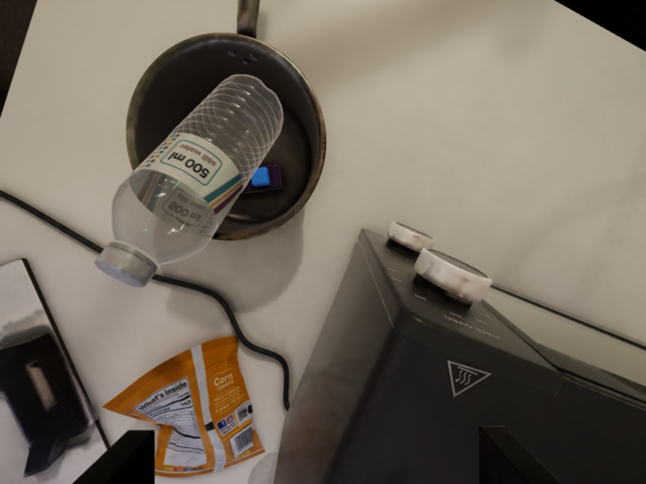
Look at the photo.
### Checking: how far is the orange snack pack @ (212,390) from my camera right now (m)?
0.318 meters

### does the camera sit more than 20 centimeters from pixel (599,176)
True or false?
true

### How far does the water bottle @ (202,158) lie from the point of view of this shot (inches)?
7.5 inches

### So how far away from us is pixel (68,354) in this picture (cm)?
32.9 centimeters

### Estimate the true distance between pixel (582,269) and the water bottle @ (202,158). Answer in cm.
40.3 centimeters

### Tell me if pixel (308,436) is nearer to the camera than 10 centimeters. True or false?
false

